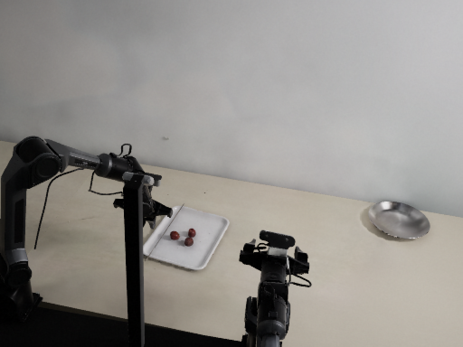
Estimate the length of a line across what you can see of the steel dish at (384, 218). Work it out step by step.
Physical size ≈ 19.8 cm
Opposite edges: (368, 212), (430, 227)
Size in the image = √((430 - 368)² + (227 - 212)²) = 64 px
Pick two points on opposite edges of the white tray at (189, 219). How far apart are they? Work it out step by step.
Physical size ≈ 19.4 cm
Opposite edges: (156, 228), (216, 246)
Size in the image = √((216 - 156)² + (246 - 228)²) = 63 px
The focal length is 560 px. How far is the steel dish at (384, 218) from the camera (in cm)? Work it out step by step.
Depth = focal length · physical size / size in the image = 560 · 19.8 / 64 = 173.2 cm
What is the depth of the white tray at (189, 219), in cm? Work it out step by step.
Depth = focal length · physical size / size in the image = 560 · 19.4 / 63 = 172.4 cm
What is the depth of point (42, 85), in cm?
190.5
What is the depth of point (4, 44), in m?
1.85
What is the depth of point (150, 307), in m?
1.43
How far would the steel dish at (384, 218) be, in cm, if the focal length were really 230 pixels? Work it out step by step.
Depth = focal length · physical size / size in the image = 230 · 19.8 / 64 = 71.2 cm
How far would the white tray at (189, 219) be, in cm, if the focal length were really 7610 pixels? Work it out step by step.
Depth = focal length · physical size / size in the image = 7610 · 19.4 / 63 = 2343.4 cm
